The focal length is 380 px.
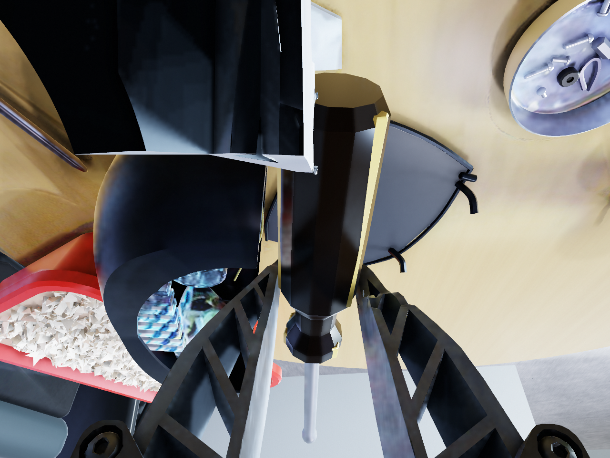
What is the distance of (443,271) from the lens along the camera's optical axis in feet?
1.33

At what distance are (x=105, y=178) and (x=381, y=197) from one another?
20.1cm

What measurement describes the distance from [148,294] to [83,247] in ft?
0.58

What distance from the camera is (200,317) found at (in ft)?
1.11

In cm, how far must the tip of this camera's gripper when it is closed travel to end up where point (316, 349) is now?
2.6

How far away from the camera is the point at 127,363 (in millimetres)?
447

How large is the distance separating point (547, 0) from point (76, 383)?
1.44 m

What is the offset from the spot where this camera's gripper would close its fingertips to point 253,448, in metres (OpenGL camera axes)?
(-0.014, -0.032, 0.041)

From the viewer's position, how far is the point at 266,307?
9.0 centimetres

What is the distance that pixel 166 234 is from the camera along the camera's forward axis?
0.16 meters

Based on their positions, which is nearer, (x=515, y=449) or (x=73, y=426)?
(x=515, y=449)

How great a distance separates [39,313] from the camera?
34.4 cm

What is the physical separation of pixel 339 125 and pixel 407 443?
5.5 cm

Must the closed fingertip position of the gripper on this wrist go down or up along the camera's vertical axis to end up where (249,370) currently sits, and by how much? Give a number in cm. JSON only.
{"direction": "down", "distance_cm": 1.7}

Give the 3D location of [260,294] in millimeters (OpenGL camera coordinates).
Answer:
(-11, -16, -94)

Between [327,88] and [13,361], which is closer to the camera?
[327,88]

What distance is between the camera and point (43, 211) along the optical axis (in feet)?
1.09

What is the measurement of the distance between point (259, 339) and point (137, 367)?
44.8cm

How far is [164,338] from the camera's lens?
0.931 feet

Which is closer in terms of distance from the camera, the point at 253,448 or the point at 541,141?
the point at 253,448

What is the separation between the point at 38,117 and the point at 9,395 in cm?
103.9

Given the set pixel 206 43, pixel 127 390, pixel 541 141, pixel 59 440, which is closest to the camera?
pixel 206 43

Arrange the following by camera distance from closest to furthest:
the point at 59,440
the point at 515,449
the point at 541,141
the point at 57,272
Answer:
the point at 515,449 < the point at 541,141 < the point at 57,272 < the point at 59,440

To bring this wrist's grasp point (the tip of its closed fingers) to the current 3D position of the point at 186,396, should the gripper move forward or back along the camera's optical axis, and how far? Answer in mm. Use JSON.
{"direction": "back", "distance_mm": 41}

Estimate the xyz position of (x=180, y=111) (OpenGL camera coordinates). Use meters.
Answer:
(-0.006, 0.006, -0.018)

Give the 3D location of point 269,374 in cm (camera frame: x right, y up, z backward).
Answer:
(-0.9, -3.5, -9.1)

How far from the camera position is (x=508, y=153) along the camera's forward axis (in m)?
0.28
